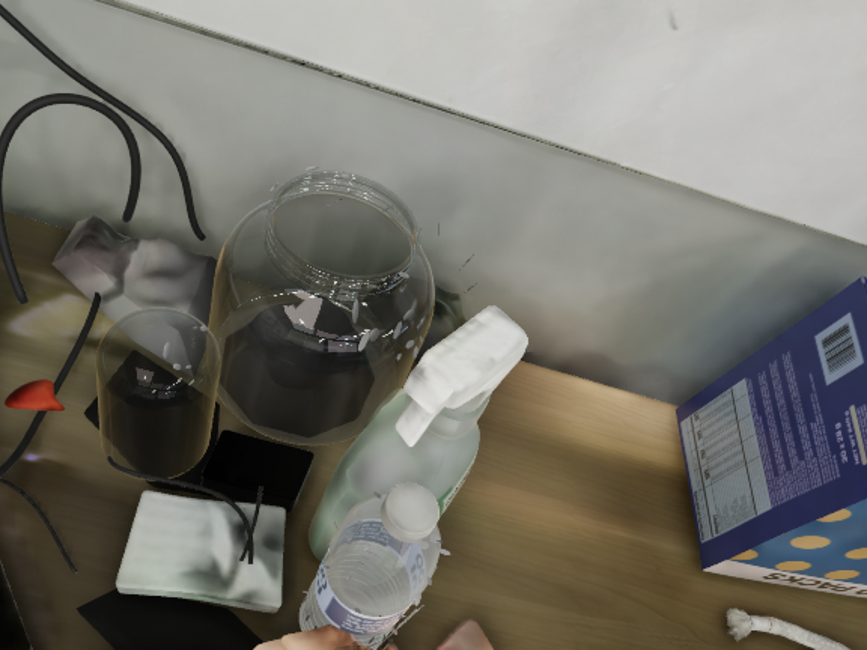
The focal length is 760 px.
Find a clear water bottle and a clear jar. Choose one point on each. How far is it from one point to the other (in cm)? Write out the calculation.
Clear water bottle: at (404, 540), depth ≈ 41.2 cm
Clear jar: at (337, 342), depth ≈ 54.4 cm
Offset across the image ≈ 11.5 cm
Depth offset = 54.4 - 41.2 = 13.2 cm
Straight-line distance = √(offset across the image² + depth offset²) = √(11.5² + 13.2²) = 17.5 cm
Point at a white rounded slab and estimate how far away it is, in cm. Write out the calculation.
Location: (170, 554)
Opposite edges: (128, 540), (282, 560)
Apparent size = √((282 - 128)² + (560 - 540)²) = 155 px
Physical size ≈ 10.9 cm
Depth = focal length · physical size / apparent size = 760 · 10.9 / 155 = 53.4 cm
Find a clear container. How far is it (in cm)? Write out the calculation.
Location: (154, 419)
Opposite edges: (96, 382), (215, 399)
Apparent size = √((215 - 96)² + (399 - 382)²) = 120 px
Physical size ≈ 8.1 cm
Depth = focal length · physical size / apparent size = 760 · 8.1 / 120 = 51.3 cm
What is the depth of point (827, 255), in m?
0.659
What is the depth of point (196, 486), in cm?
56.2
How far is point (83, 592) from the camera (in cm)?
53.0
